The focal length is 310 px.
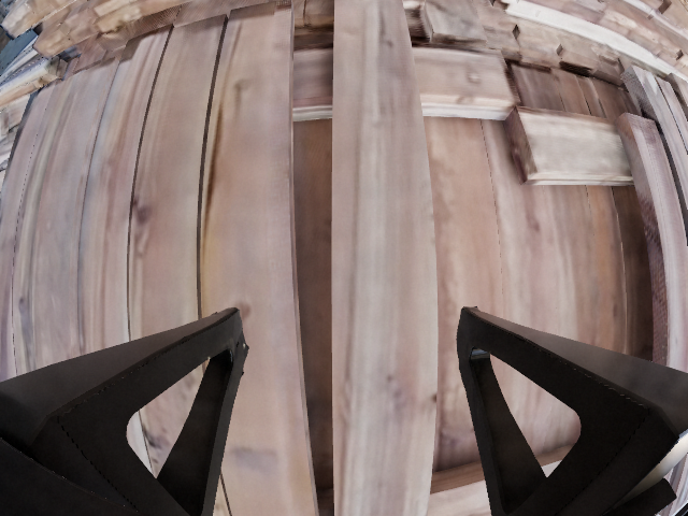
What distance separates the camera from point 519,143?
21.3 centimetres

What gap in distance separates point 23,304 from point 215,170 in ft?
0.711

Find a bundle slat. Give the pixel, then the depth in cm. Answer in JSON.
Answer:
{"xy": [378, 299], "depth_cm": 16.2}

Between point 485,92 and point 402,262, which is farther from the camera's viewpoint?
point 485,92

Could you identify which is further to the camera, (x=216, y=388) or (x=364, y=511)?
(x=364, y=511)

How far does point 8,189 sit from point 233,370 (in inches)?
13.54

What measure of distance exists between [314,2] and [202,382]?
1.010 feet

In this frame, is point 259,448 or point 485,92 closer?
point 259,448

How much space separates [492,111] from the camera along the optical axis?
22.2cm

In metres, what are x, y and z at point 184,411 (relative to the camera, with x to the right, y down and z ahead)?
(-0.095, 0.091, 0.155)

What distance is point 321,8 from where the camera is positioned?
0.727 ft

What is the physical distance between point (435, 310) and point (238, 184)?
0.433ft

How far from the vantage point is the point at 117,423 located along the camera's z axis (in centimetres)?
3.4

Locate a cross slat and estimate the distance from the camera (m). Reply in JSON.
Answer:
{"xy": [547, 138], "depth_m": 0.201}

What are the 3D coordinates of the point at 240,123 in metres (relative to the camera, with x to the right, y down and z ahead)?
(-0.066, -0.086, 0.180)

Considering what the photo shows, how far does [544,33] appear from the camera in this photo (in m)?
0.225

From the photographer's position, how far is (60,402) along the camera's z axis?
2.6cm

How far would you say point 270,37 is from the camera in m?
0.192

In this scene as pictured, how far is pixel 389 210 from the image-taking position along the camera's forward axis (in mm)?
169
